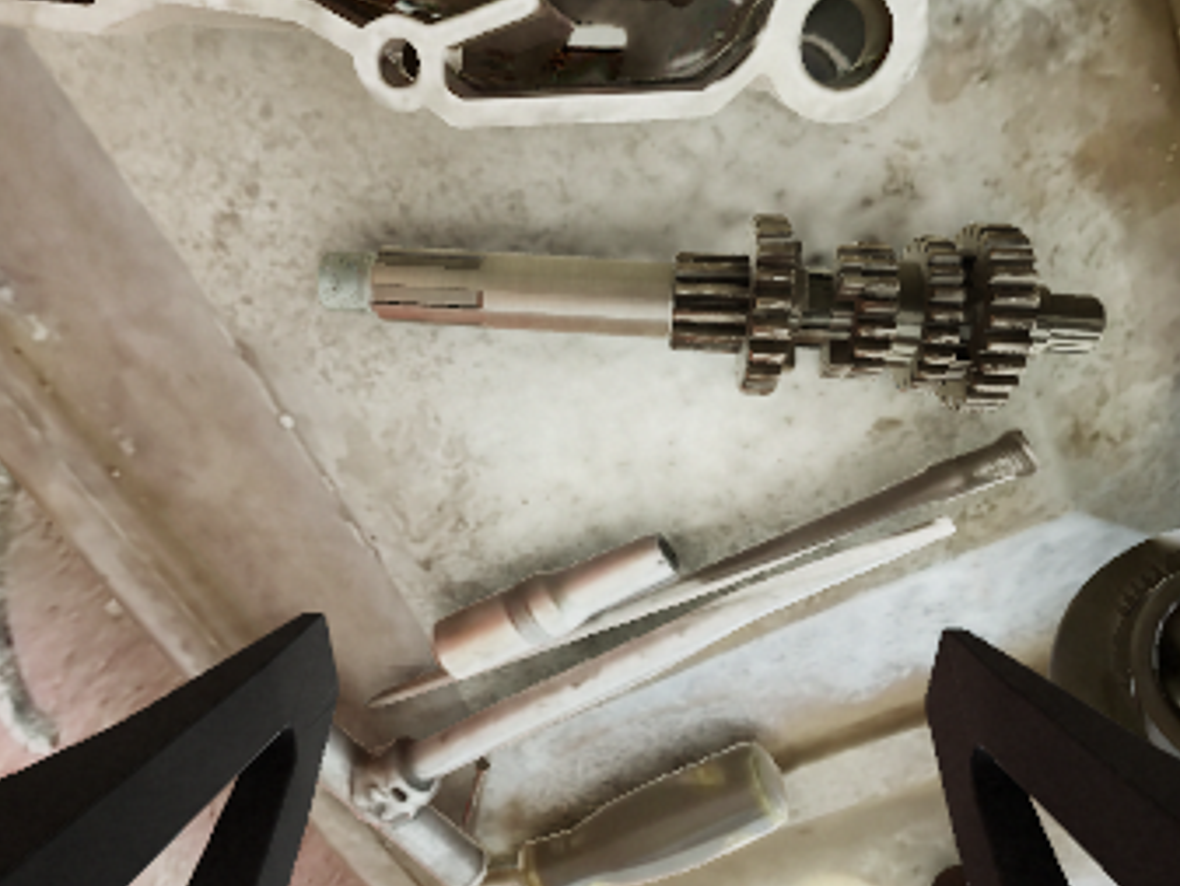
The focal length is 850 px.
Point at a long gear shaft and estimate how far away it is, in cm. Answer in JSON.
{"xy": [905, 323], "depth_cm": 21.6}
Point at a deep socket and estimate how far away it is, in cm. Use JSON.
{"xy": [509, 614], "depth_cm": 27.9}
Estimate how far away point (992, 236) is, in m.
0.211
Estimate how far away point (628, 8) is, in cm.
20.3
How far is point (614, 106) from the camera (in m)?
0.132
